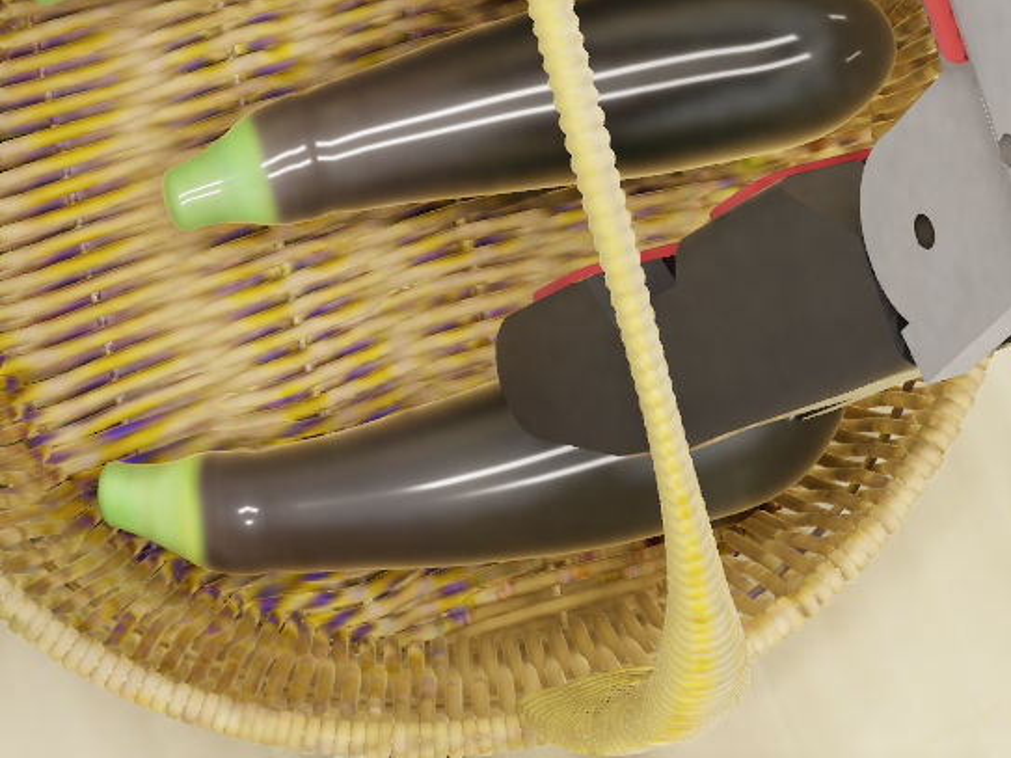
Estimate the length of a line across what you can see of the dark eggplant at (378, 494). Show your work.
True size ≈ 3.1 cm
Edge pixels: (369, 423), (388, 569)
Size in the image = √((388 - 369)² + (569 - 423)²) = 147 px
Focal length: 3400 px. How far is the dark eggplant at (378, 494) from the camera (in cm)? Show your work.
Distance from the camera = focal length × true size / size in the image = 3400 × 3.1 / 147 = 71.7 cm
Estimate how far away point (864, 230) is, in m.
0.559
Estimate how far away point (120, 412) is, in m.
0.751
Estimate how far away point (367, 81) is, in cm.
74.2
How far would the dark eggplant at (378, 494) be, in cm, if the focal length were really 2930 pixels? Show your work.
Distance from the camera = focal length × true size / size in the image = 2930 × 3.1 / 147 = 61.8 cm
